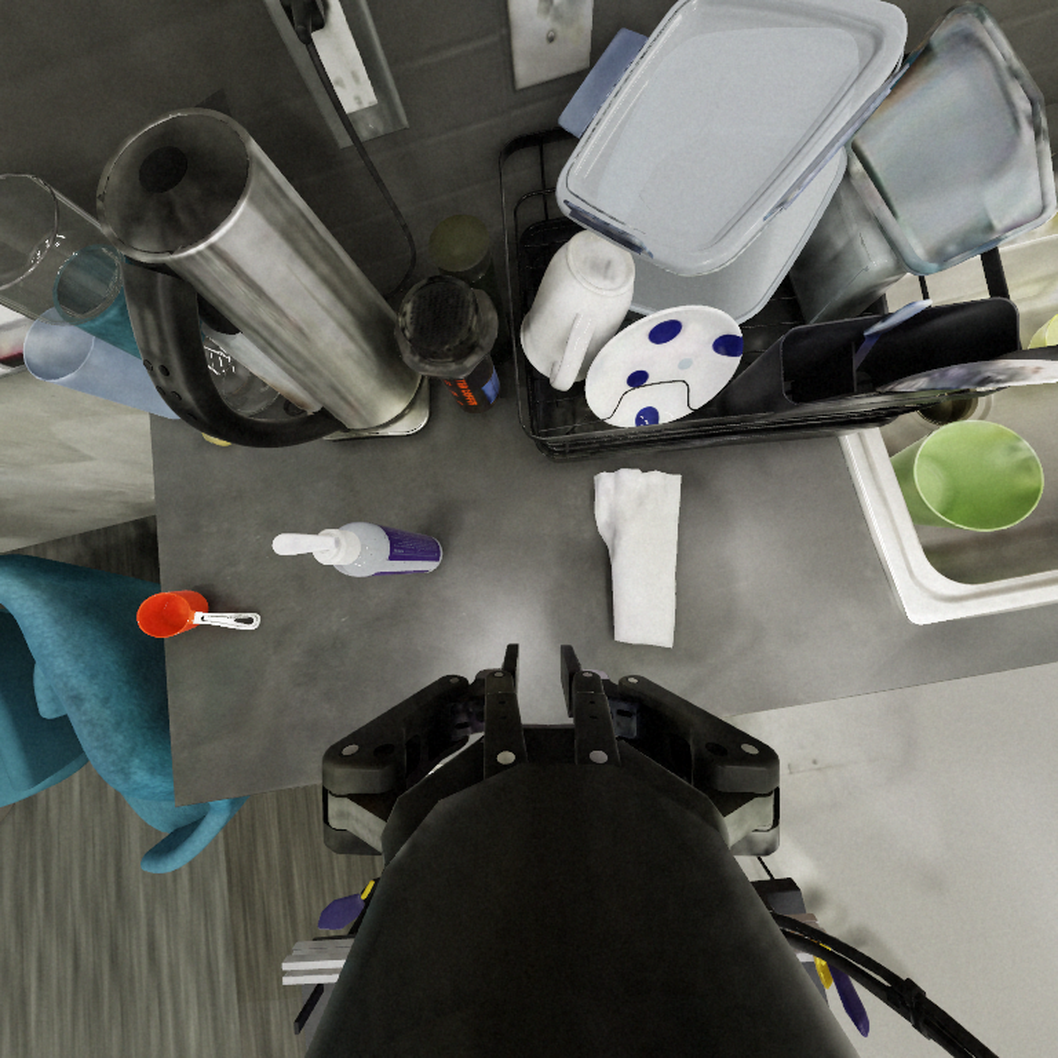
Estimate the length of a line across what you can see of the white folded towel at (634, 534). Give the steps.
True size ≈ 20.1 cm
Opposite edges: (630, 643), (637, 470)
Apparent size = √((637 − 630)² + (643 − 470)²) = 173 px
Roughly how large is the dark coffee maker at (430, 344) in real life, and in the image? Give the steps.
True size ≈ 9.7 cm
Opposite edges: (395, 345), (494, 343)
Apparent size = √((494 − 395)² + (345 − 343)²) = 99 px
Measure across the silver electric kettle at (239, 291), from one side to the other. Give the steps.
True size ≈ 17.0 cm
Opposite edges: (144, 365), (325, 227)
Apparent size = √((325 − 144)² + (365 − 227)²) = 228 px
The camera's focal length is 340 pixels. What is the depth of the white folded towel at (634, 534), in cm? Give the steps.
Distance = focal length × true size ÷ apparent size = 340 × 20.1 ÷ 173 = 39.5 cm
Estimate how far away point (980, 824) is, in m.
1.04
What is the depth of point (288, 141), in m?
0.30
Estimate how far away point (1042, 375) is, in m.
0.17
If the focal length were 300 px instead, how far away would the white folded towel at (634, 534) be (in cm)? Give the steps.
Distance = focal length × true size ÷ apparent size = 300 × 20.1 ÷ 173 = 34.9 cm
